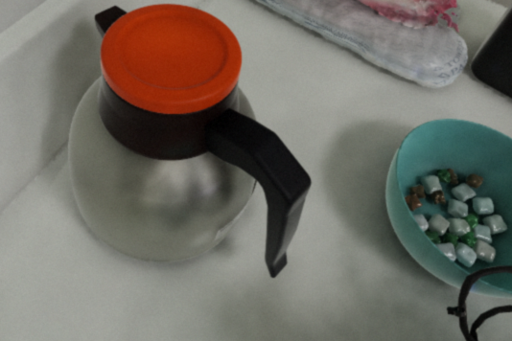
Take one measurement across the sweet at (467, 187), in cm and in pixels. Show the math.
True size ≈ 3.6 cm
Endpoints: (456, 197), (482, 177)
Size in pixels = √((482 − 456)² + (197 − 177)²) = 33 px
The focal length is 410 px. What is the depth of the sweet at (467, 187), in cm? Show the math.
Distance from the camera = focal length × true size / size in pixels = 410 × 3.6 / 33 = 44.7 cm
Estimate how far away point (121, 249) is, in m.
0.339
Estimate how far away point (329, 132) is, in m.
0.471
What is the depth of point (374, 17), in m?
0.525
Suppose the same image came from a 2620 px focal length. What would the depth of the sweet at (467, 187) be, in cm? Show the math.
Distance from the camera = focal length × true size / size in pixels = 2620 × 3.6 / 33 = 285.8 cm
